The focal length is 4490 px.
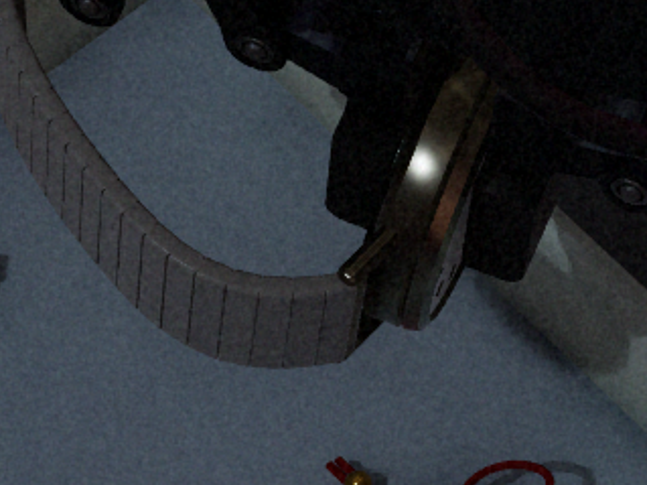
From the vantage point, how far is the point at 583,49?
0.472 meters

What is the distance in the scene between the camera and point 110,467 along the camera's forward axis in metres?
0.595

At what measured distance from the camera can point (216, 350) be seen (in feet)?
1.709

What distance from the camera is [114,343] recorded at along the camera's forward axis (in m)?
0.605

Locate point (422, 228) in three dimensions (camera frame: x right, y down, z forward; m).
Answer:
(0.011, -0.002, 0.508)

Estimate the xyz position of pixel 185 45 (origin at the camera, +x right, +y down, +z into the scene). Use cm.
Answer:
(-1.9, -2.8, 63.0)

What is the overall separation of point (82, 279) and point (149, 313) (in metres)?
0.088

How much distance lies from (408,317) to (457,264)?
2.1cm

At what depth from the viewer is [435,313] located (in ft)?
1.743

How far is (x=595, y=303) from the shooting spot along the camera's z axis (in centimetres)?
58.0

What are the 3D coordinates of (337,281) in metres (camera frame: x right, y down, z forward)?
(0.002, 0.004, 0.508)

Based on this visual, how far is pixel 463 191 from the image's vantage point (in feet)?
1.661

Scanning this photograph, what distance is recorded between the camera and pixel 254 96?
2.051ft

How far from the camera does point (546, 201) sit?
0.517 meters
